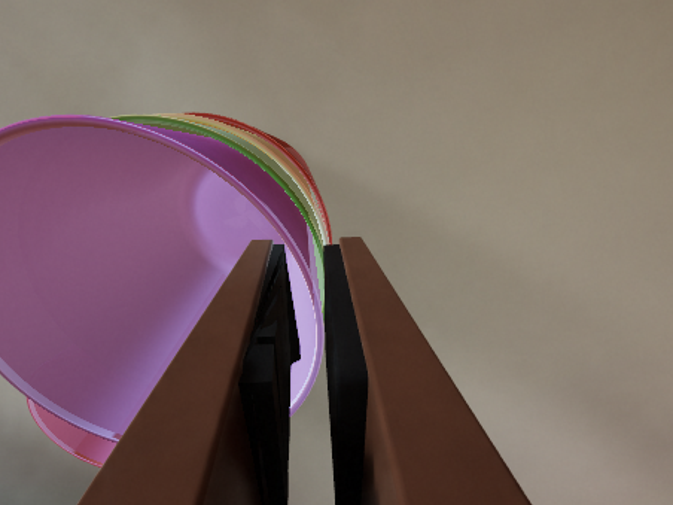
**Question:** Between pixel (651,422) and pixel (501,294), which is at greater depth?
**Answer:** pixel (651,422)

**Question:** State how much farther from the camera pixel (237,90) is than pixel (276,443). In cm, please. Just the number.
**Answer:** 13.2

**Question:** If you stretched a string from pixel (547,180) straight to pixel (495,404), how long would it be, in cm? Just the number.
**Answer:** 15.7

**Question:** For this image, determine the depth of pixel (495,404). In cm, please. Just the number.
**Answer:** 24.1

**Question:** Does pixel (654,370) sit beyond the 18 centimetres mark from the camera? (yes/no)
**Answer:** Yes

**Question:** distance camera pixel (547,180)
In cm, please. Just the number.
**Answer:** 18.3

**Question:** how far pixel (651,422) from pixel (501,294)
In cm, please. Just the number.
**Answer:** 16.4

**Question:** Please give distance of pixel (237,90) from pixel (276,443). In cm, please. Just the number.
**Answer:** 16.9

